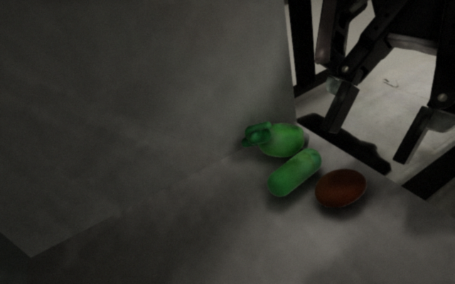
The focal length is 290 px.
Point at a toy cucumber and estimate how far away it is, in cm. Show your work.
Location: (304, 162)
Endpoints: (270, 191), (319, 153)
Span in the image = √((319 - 270)² + (191 - 153)²) = 62 px
Physical span ≈ 5.2 cm
Distance from the camera = focal length · physical span / span in the image = 290 · 5.2 / 62 = 24.3 cm
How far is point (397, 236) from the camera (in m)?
0.183
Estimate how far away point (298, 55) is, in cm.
130.2
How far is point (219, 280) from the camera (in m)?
0.186
